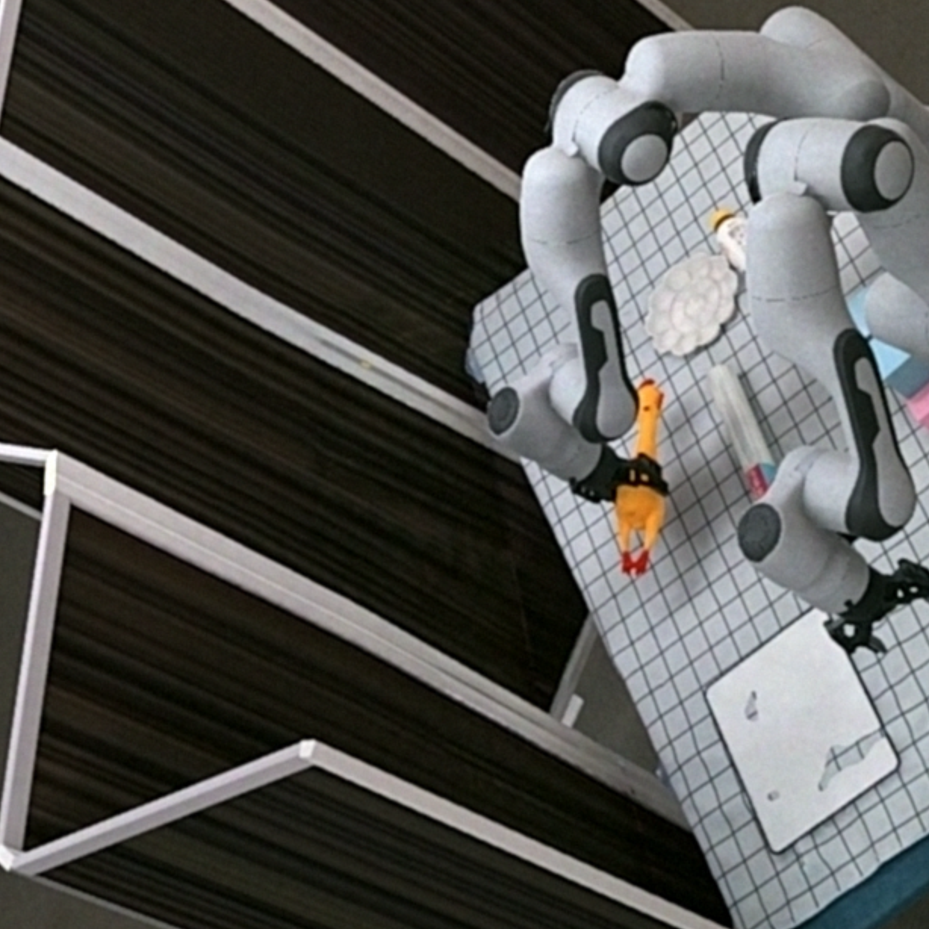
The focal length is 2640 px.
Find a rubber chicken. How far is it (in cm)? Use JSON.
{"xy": [640, 503], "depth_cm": 392.7}
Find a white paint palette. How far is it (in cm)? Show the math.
Position in the image: (702, 303)
Edges: (646, 328), (736, 279)
Size in pixels = sqrt((736 - 646)^2 + (328 - 279)^2) = 102 px
Real size ≈ 17.0 cm
Distance from the camera = focal length * real size / size in pixels = 2640 * 17.0 / 102 = 440.0 cm
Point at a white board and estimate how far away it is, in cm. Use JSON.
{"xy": [793, 690], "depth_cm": 370.9}
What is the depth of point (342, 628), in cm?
369.9
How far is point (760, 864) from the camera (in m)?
3.639
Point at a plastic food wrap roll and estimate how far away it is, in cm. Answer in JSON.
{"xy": [730, 409], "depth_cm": 394.6}
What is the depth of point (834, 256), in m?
3.101
